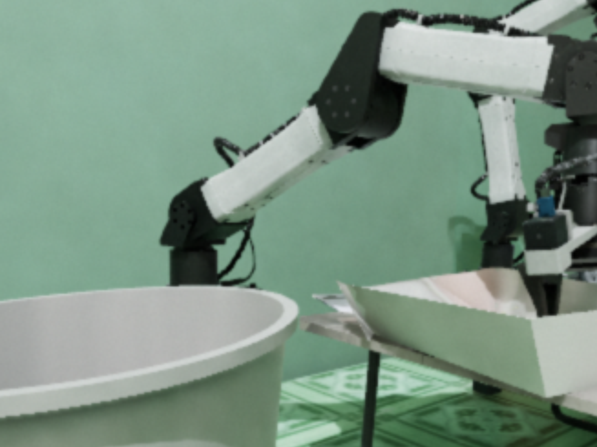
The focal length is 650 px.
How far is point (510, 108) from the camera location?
1.225 metres

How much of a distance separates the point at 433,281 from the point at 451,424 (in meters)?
0.402

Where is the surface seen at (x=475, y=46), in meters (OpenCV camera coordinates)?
(0.179, -0.172, 0.661)

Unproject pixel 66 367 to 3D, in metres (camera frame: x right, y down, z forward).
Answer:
(-0.193, 0.127, 0.578)

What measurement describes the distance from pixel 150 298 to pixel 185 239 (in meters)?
0.281

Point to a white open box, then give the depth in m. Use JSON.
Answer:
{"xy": [596, 353], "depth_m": 0.518}

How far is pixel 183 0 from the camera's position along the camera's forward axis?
1.193 metres

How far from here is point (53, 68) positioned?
3.519ft

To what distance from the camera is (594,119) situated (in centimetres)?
61.8

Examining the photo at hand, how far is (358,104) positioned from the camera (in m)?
0.713

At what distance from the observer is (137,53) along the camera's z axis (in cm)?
114.8

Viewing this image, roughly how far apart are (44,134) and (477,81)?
680 millimetres

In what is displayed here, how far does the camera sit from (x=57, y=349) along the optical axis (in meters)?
0.576

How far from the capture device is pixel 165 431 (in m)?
0.317

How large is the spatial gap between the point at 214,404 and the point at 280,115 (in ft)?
3.363

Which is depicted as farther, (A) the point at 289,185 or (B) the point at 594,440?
(B) the point at 594,440
